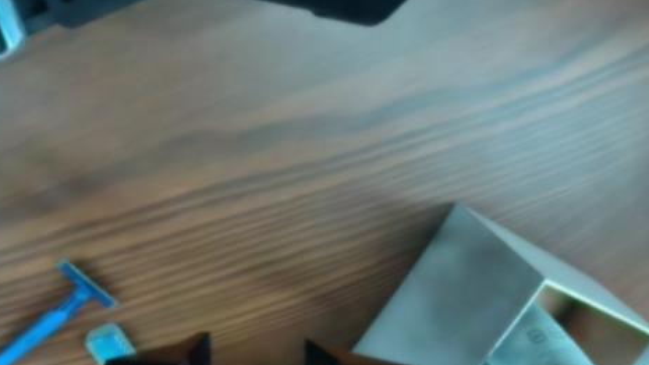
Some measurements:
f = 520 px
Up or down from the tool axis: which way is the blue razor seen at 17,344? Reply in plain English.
Shift down.
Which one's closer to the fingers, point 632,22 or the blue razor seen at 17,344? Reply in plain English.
That would be the blue razor seen at 17,344.
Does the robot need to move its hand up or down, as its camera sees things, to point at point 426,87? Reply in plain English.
Should be up.
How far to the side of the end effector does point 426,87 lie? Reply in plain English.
10.0 cm to the right, roughly.
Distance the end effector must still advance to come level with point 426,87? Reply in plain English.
Approx. 11.3 cm.
